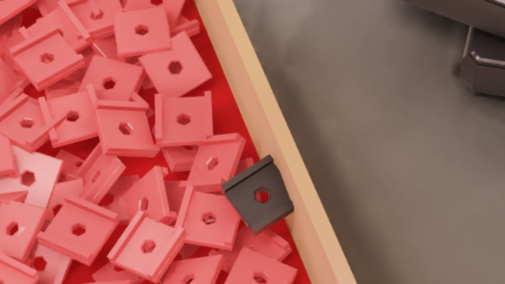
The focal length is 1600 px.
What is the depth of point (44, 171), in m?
0.38
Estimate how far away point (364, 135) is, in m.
0.40
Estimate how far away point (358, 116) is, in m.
0.40
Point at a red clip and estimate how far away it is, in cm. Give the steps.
Location: (148, 42)
Edge pixels: (115, 38), (169, 30)
Apparent size = sqrt((169 - 115)^2 + (38 - 30)^2) = 55 px
Physical size ≈ 1.4 cm
Distance = focal length * physical size / apparent size = 1600 * 1.4 / 55 = 40.7 cm
